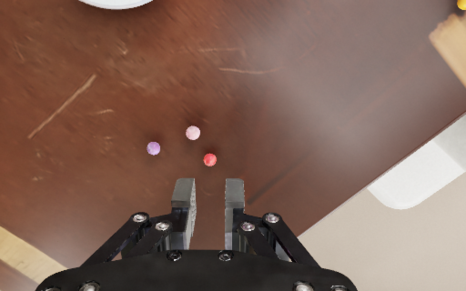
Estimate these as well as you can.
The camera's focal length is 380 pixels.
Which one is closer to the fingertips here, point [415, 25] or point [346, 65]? point [346, 65]
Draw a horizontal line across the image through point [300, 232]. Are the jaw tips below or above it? above
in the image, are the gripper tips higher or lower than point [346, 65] lower
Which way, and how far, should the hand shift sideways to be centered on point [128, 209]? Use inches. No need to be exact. 2 left
